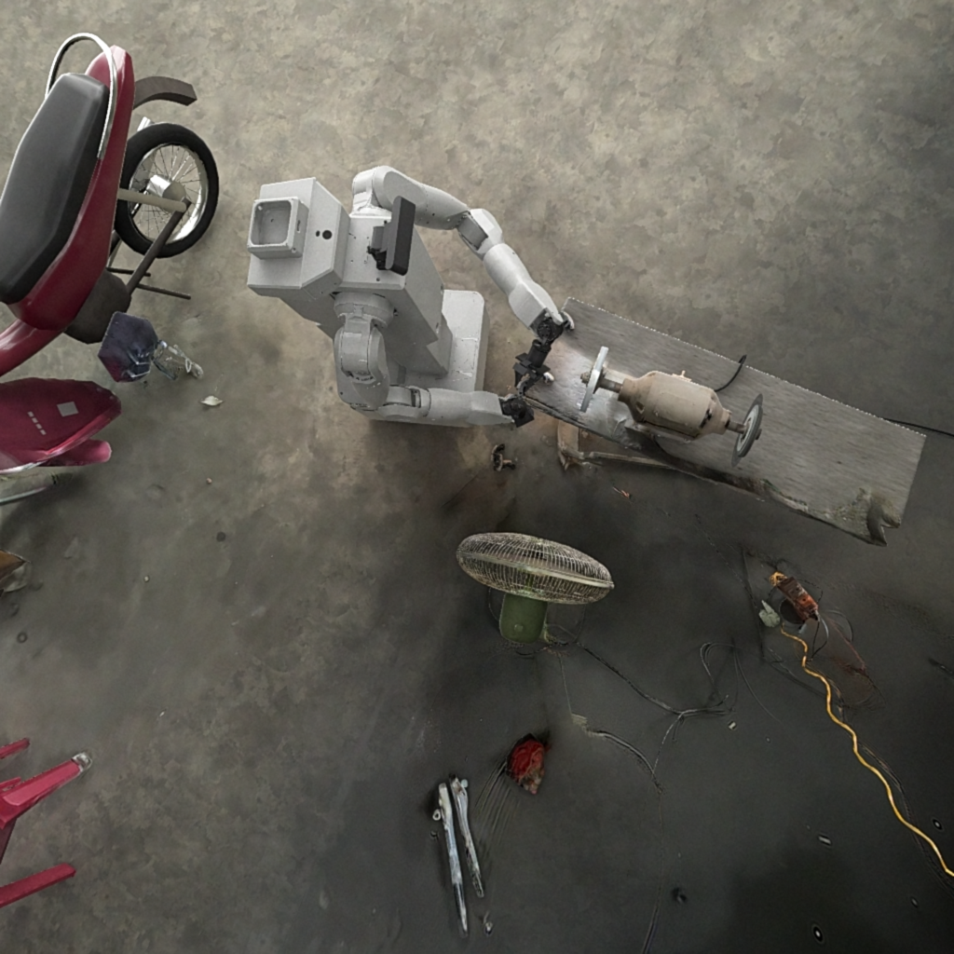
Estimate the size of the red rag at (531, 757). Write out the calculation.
Physical size ≈ 17.8 cm
Edge pixels: (516, 783), (540, 743)
Size in pixels = √((540 - 516)² + (783 - 743)²) = 47 px
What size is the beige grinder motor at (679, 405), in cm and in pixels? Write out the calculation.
Physical size ≈ 32.8 cm
Edge pixels: (621, 387), (729, 422)
Size in pixels = √((729 - 621)² + (422 - 387)²) = 114 px
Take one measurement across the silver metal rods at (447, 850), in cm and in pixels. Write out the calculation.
Physical size ≈ 56.5 cm
Edge pixels: (438, 784), (460, 937)
Size in pixels = √((460 - 438)² + (937 - 784)²) = 155 px
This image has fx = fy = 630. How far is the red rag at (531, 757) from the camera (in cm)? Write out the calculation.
Distance from the camera = focal length · physical size / size in pixels = 630 · 17.8 / 47 = 238.6 cm
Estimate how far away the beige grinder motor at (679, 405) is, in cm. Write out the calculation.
Distance from the camera = focal length · physical size / size in pixels = 630 · 32.8 / 114 = 181.3 cm
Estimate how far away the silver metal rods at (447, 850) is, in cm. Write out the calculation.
Distance from the camera = focal length · physical size / size in pixels = 630 · 56.5 / 155 = 229.6 cm
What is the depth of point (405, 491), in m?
2.638
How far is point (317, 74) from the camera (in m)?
2.886
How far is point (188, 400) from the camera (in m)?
2.825
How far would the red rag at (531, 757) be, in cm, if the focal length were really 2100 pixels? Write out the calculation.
Distance from the camera = focal length · physical size / size in pixels = 2100 · 17.8 / 47 = 795.3 cm
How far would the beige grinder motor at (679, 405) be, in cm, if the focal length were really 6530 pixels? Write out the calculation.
Distance from the camera = focal length · physical size / size in pixels = 6530 · 32.8 / 114 = 1878.8 cm
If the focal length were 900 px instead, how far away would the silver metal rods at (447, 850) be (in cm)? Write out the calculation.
Distance from the camera = focal length · physical size / size in pixels = 900 · 56.5 / 155 = 328.1 cm
